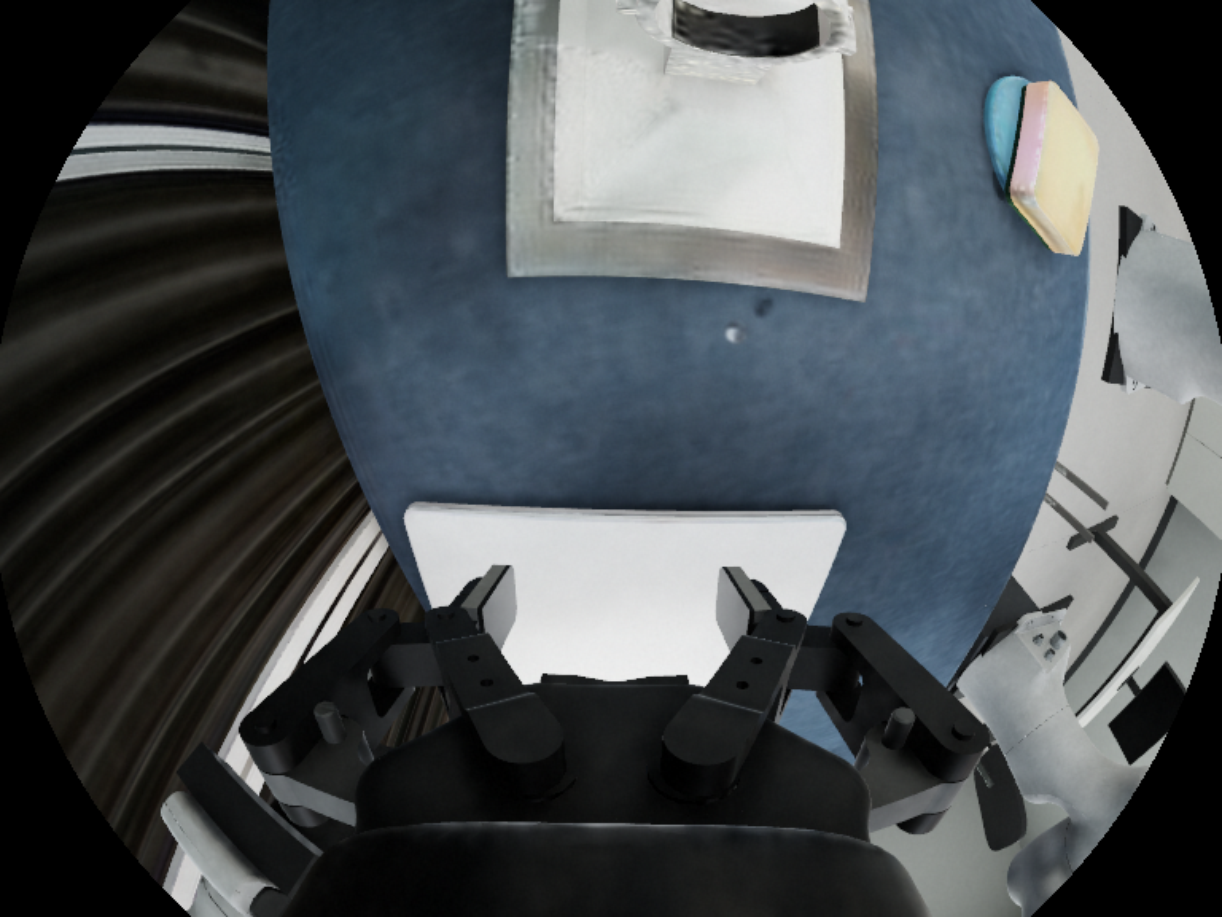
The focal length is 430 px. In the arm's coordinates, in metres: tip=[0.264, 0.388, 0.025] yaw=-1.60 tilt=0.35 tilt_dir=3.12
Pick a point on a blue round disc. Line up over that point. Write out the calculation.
Blue round disc: at (995, 161)
Going straight down, the gripper lands at: (616, 450)
Gap right in the picture ≈ 0.238 m
Gap up in the picture ≈ 0.208 m
Picture right, in the arm's axes = (cos(yaw), sin(yaw)) = (cos(-1.60), sin(-1.60)) = (-0.029, -1.000)
Picture up, in the arm's axes = (-sin(yaw), cos(yaw)) = (1.000, -0.029)
Move = gap right · picture right + gap up · picture up = 0.238 · (-0.029, -1.000) + 0.208 · (1.000, -0.029) = (0.201, -0.244) m
Target = tip + move = (0.264, 0.388) + (0.201, -0.244) = (0.465, 0.144) m
Length of the move = √(0.201² + (-0.244)²) = 0.316 m
Lined up before moving (within 0.02 m)? 0.316 ≥ 0.02, so no
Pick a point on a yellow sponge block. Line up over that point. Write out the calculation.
Yellow sponge block: at (1028, 215)
Going straight down, the gripper lands at: (616, 450)
Gap right in the picture ≈ 0.257 m
Gap up in the picture ≈ 0.178 m
Picture right, in the arm's axes = (cos(yaw), sin(yaw)) = (cos(-1.60), sin(-1.60)) = (-0.029, -1.000)
Picture up, in the arm's axes = (-sin(yaw), cos(yaw)) = (1.000, -0.029)
Move = gap right · picture right + gap up · picture up = 0.257 · (-0.029, -1.000) + 0.178 · (1.000, -0.029) = (0.171, -0.262) m
Target = tip + move = (0.264, 0.388) + (0.171, -0.262) = (0.435, 0.126) m
Length of the move = √(0.171² + (-0.262)²) = 0.313 m
Lined up before moving (within 0.02 m)? 0.313 ≥ 0.02, so no
